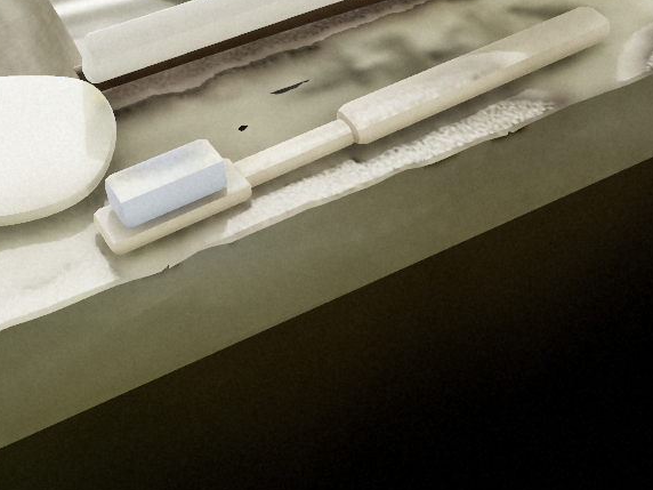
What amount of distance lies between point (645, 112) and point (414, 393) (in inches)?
3.62

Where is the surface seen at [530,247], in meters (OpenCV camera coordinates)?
(0.048, 0.001, 0.233)

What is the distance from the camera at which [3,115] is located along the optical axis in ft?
0.781

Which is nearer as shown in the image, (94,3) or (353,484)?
(353,484)

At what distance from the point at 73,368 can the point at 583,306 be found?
0.449 ft

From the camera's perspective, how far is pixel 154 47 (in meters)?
0.233

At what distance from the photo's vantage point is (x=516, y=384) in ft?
0.900

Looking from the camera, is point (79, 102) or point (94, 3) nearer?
point (79, 102)

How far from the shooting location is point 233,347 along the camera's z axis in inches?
7.95

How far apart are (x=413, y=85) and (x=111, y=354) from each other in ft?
0.323

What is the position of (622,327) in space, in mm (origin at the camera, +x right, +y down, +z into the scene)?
(87, 24, 285)

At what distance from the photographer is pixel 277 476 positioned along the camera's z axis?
24.2 centimetres

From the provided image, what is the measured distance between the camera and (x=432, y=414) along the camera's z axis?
10.27 inches

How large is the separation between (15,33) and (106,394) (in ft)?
1.635

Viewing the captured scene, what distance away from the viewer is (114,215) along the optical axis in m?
0.220

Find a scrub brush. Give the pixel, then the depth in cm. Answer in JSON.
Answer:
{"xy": [183, 178], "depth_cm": 21.5}

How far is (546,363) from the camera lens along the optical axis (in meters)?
0.275
